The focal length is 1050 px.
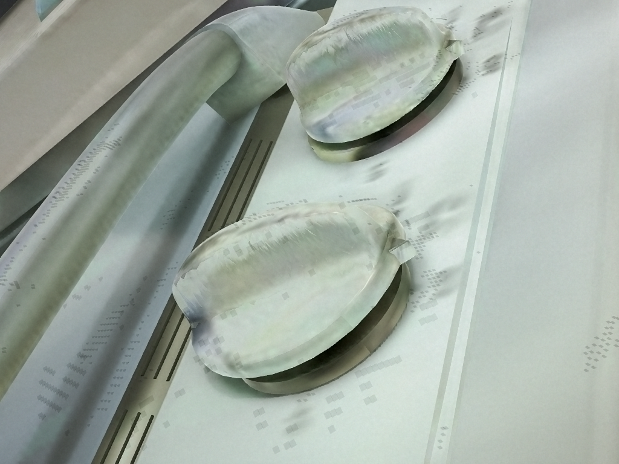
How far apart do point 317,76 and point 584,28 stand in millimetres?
79

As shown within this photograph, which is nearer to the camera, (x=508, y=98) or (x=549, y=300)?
(x=549, y=300)

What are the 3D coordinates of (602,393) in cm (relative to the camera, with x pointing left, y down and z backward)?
(-5.3, 2.9, -18.7)

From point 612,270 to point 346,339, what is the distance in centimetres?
6.2

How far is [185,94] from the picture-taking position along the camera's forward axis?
35.1 centimetres

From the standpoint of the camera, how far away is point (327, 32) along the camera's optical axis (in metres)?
0.31

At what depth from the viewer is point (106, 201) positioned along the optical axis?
12.08 inches

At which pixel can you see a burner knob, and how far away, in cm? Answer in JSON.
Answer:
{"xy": [319, 298], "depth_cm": 23.6}

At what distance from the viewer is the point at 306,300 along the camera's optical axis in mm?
238

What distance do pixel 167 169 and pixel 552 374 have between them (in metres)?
0.27

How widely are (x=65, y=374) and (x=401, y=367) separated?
0.16 m

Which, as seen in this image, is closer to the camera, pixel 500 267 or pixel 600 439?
pixel 600 439

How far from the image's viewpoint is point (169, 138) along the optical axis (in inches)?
13.39

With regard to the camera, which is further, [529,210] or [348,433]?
[529,210]

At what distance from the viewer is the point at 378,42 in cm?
30.0

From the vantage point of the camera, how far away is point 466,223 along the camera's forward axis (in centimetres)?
25.3

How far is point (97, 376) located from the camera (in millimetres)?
323

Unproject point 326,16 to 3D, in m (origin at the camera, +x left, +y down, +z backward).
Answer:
(-0.007, -0.089, -0.430)
